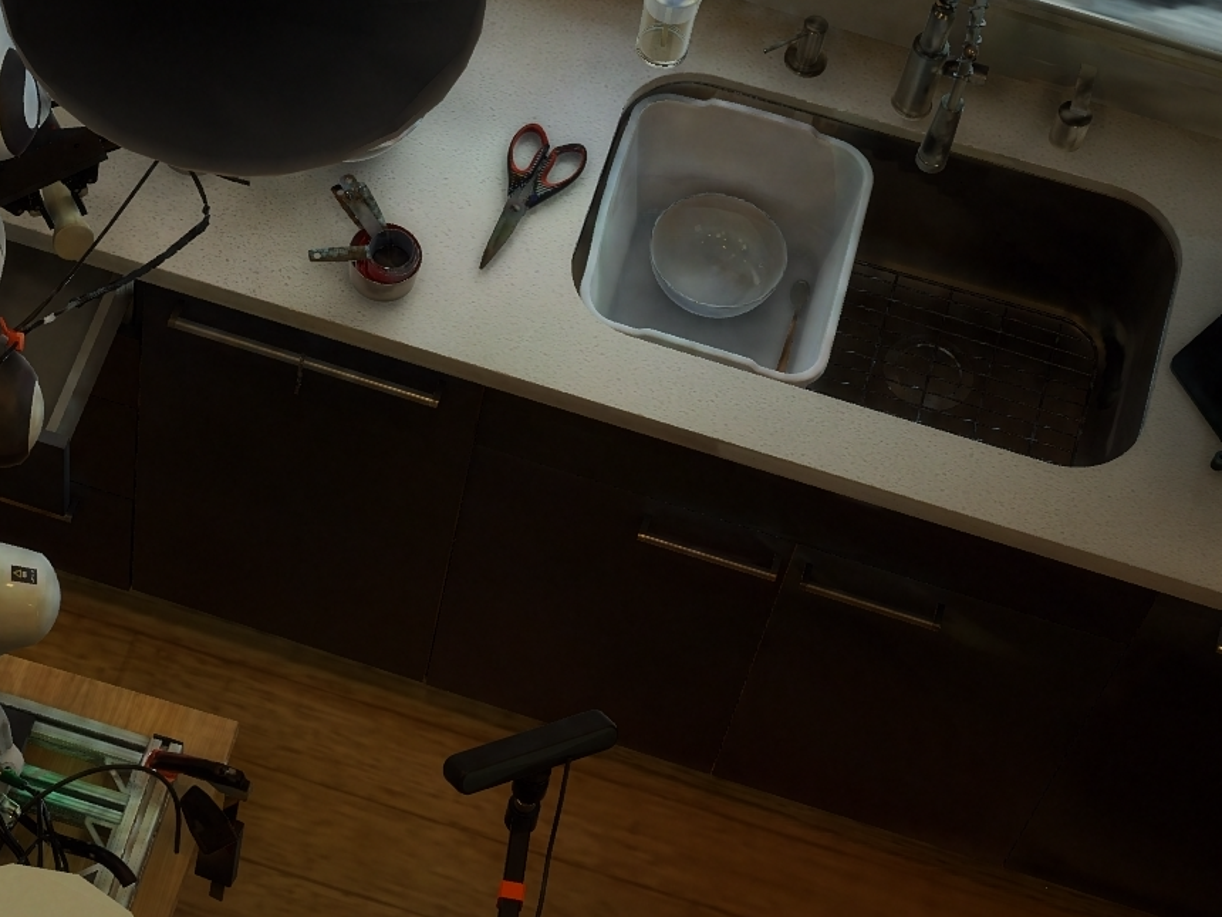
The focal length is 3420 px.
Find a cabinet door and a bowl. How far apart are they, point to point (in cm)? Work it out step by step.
Cabinet door: at (517, 621), depth ≈ 438.5 cm
Bowl: at (723, 272), depth ≈ 424.2 cm
Difference in the image plane ≈ 50.4 cm
Depth difference = 438.5 − 424.2 = 14.3 cm
Total distance = √(difference in the image plane² + depth difference²) = √(50.4² + 14.3²) = 52.4 cm
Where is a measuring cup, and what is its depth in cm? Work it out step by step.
Location: (390, 242)
Edges: (308, 250), (413, 250)
Size in pixels = 413 − 308 = 105 px
Actual size ≈ 12.4 cm
Depth = focal length × actual size ÷ size in pixels = 3420 × 12.4 ÷ 105 = 403.9 cm
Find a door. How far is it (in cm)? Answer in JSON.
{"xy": [956, 742], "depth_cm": 428.9}
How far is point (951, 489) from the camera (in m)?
3.850
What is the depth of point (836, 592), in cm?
403.3
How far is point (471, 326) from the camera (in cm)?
392.2
